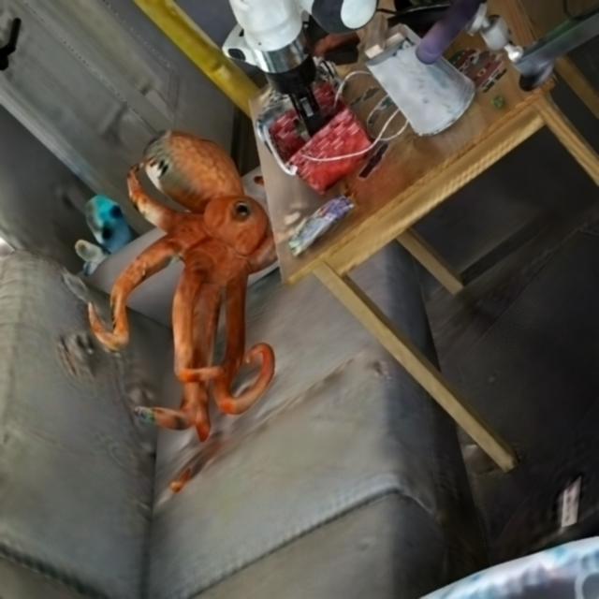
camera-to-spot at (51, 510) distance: 3.78 meters
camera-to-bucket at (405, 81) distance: 3.01 meters
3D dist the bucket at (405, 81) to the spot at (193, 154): 1.17 meters
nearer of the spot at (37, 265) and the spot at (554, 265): the spot at (554, 265)
